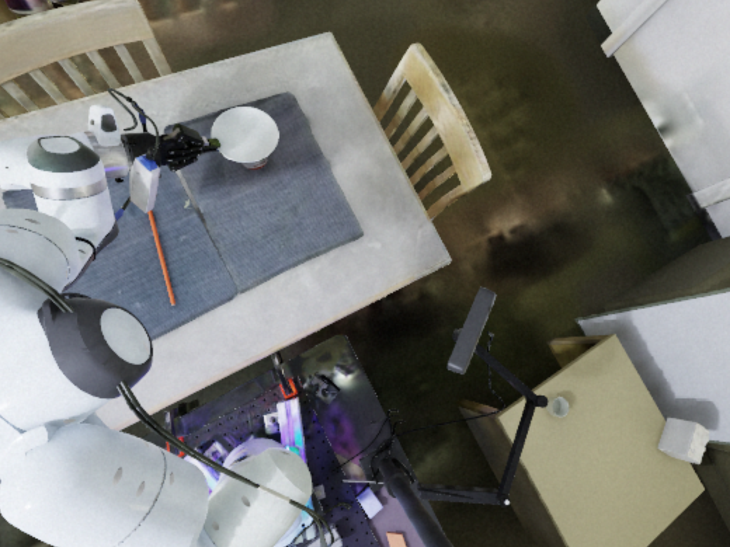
1. Depth to the small whitish block at pixel (677, 431), please. (in meters)
1.400 m from the camera.
2. How far does the white plate at pixel (253, 129) lie from the point of view of this shot (meters)?
It's roughly 1.014 m from the lens.
3. Which is farther out, the surface at (694, 295) or the chair at pixel (32, 42)?
The surface at (694, 295).
4. Please report the distance between the lens and the surface at (497, 250). (in meters)
Roughly 1.985 m.
5. Between the surface at (83, 125) and the surface at (72, 535), what's closest to the camera?
Closer: the surface at (72, 535)
6. Which of the surface at (166, 2) and the surface at (72, 514) is the camera farther from?
The surface at (166, 2).
7. Estimate, in the real 3D scene, the distance from the surface at (166, 2) to the small whitish block at pixel (677, 431). (in meters)
~2.666 m
8. Camera distance of the surface at (21, 326) (meters)?
It's about 0.493 m away.
